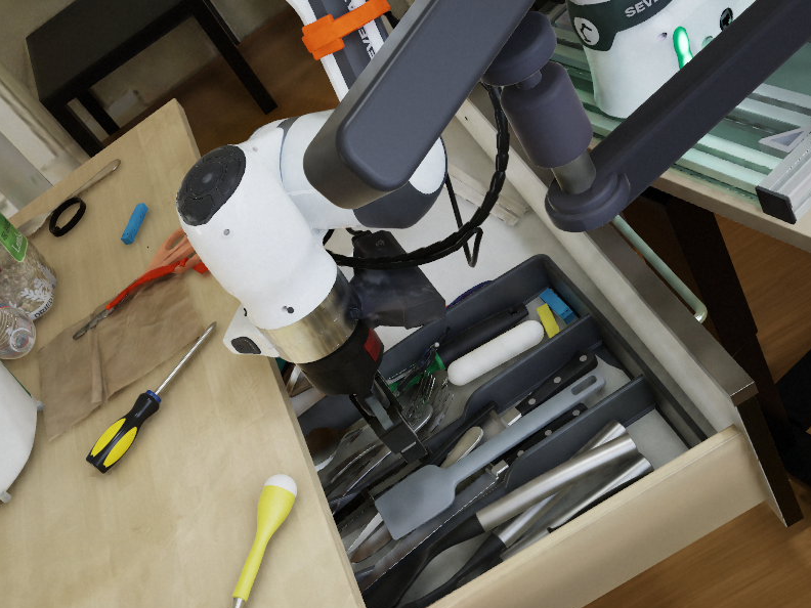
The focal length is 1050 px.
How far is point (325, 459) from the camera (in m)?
1.15
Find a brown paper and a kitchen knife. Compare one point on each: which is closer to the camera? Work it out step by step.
Brown paper: at (77, 377), depth ≈ 117.7 cm
Kitchen knife: at (471, 493), depth ≈ 102.1 cm
Depths: 102.1 < 117.7
Closer: kitchen knife
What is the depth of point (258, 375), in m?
1.02
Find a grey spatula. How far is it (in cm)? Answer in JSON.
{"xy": [415, 492], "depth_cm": 104.5}
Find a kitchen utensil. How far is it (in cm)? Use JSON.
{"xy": [552, 482], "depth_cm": 95.3}
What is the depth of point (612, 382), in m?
1.03
